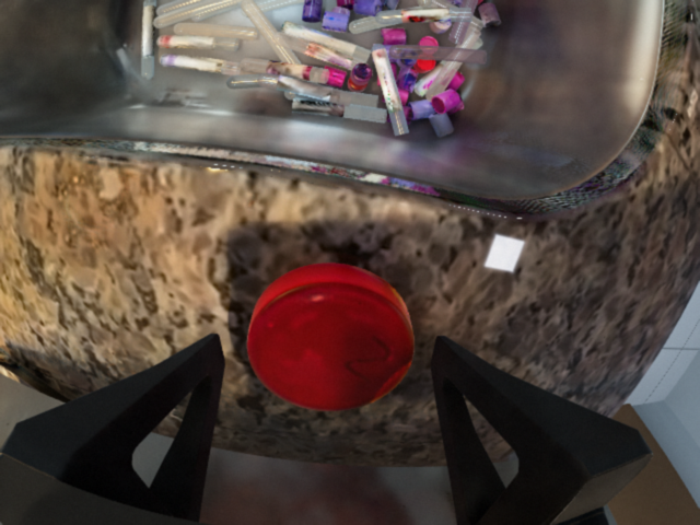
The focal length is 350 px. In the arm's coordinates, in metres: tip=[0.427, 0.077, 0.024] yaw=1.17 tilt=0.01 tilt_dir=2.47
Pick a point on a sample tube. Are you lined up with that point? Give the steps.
Sample tube: pixel (249, 66)
Where the gripper would land: (327, 334)
Error right in the image ≈ -0.070 m
Error up in the image ≈ 0.114 m
Image right, in the arm's axes = (cos(yaw), sin(yaw)) = (cos(1.17), sin(1.17)) = (0.390, 0.921)
Image up, in the arm's axes = (-sin(yaw), cos(yaw)) = (-0.921, 0.390)
Move = error right × image right + error up × image up = -0.070 × (0.390, 0.921) + 0.114 × (-0.921, 0.390) = (-0.132, -0.020) m
Goal = tip + move = (0.427, 0.077) + (-0.132, -0.020) = (0.295, 0.057) m
Length of the move = √((-0.132)² + (-0.020)²) = 0.134 m
Lined up (within 0.02 m)? 0.134 ≥ 0.02, so no
